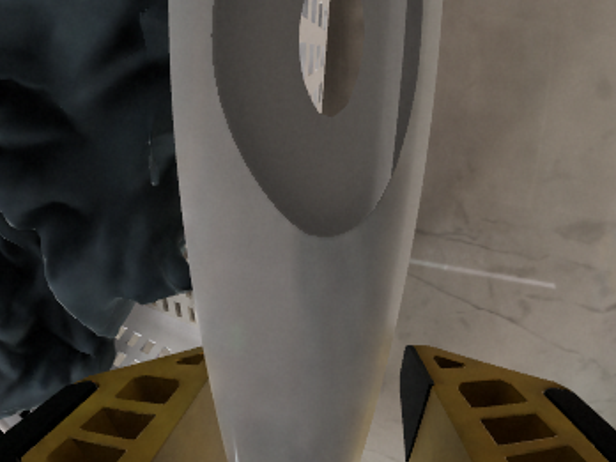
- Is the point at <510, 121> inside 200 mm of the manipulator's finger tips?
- Yes.
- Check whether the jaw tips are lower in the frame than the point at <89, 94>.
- Yes.
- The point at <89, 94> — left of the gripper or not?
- Yes.
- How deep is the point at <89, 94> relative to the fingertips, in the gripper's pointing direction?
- Roughly 4.9 cm ahead of the tips.
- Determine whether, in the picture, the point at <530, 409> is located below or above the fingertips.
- The point at <530, 409> appears below the fingertips in the picture.
